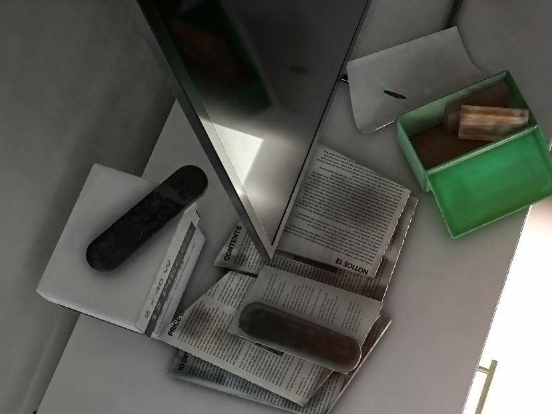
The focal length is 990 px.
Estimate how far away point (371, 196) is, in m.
1.140
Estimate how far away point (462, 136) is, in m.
1.167
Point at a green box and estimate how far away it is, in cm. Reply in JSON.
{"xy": [473, 189], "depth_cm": 111.9}
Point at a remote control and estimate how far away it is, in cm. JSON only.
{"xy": [109, 258], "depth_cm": 100.1}
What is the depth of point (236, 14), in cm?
79.2
